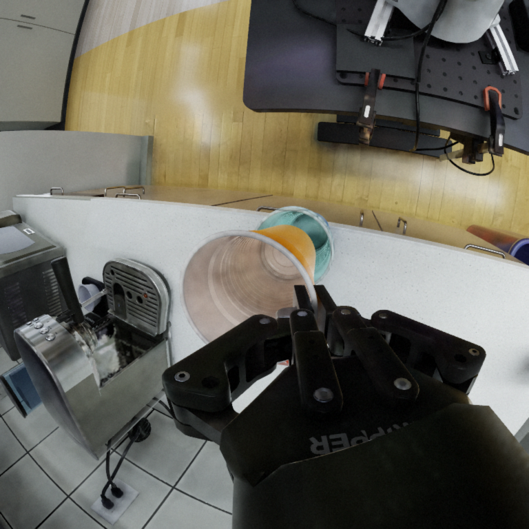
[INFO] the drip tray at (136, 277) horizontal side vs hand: left
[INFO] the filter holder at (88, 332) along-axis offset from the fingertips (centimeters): 18.3
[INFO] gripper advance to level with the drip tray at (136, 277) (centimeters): 32.4
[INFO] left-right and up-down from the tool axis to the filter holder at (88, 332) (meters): 0.327 left, then 0.156 down
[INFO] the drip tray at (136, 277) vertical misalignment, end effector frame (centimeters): 10.7 down
